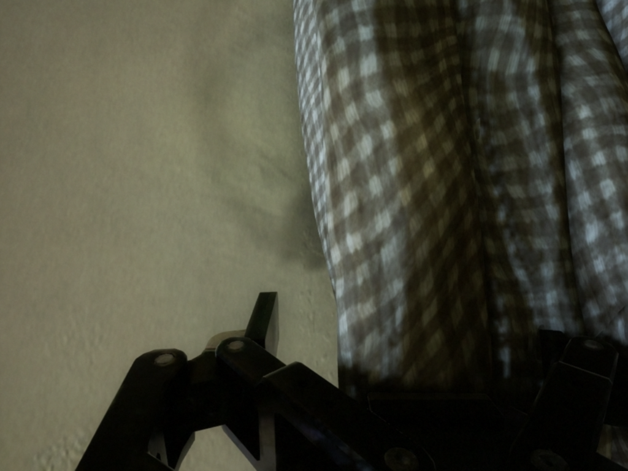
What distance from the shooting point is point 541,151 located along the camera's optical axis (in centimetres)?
12.8

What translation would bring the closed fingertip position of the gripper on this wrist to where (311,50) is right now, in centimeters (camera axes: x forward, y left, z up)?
(1.8, 3.0, 11.7)

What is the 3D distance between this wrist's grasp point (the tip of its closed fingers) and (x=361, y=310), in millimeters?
73

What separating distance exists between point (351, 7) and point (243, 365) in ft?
0.33

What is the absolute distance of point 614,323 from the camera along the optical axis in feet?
0.38

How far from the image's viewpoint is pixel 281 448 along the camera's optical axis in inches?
3.59

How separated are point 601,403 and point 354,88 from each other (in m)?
0.09

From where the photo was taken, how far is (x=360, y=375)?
98 mm

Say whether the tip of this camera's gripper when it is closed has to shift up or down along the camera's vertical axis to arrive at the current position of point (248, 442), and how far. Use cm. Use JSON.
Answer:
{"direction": "down", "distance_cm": 2.8}

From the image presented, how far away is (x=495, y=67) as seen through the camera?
13.4 cm

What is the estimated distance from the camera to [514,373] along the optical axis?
0.12 m

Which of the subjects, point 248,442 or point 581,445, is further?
point 248,442

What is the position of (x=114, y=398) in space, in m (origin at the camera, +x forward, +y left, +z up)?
(0.089, 0.046, -0.037)

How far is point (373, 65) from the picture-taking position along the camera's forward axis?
0.10 m

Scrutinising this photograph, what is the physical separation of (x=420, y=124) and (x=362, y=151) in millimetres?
19

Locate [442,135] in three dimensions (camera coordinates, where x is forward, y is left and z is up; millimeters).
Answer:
(111, -37, 28)

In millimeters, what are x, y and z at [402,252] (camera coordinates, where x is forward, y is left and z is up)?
(99, -23, -4)

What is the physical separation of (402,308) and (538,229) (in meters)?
0.06

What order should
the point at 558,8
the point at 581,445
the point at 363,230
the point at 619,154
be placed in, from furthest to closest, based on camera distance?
the point at 558,8
the point at 619,154
the point at 363,230
the point at 581,445

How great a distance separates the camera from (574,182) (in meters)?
0.13

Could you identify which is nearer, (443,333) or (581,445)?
(581,445)

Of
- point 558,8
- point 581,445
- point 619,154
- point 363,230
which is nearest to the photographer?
point 581,445

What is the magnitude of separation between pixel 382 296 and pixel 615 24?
14.5 centimetres

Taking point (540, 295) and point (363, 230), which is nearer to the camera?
point (363, 230)

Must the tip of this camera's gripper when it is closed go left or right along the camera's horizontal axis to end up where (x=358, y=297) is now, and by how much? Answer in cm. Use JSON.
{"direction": "left", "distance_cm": 1.7}

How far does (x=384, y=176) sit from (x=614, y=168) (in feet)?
0.26

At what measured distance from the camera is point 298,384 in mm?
88
